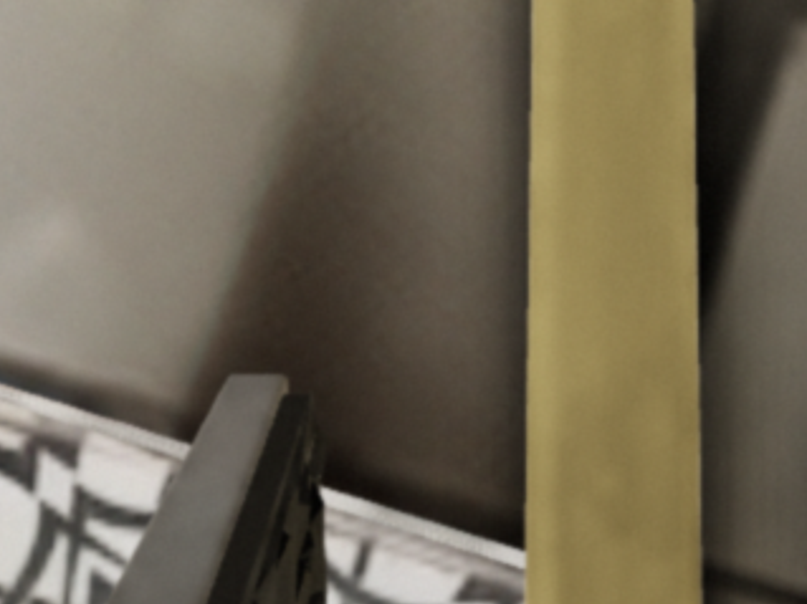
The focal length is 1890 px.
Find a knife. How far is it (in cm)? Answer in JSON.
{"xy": [641, 372], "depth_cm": 14.5}
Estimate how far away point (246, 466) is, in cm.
11.9
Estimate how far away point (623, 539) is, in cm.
14.1
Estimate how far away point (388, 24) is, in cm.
16.3
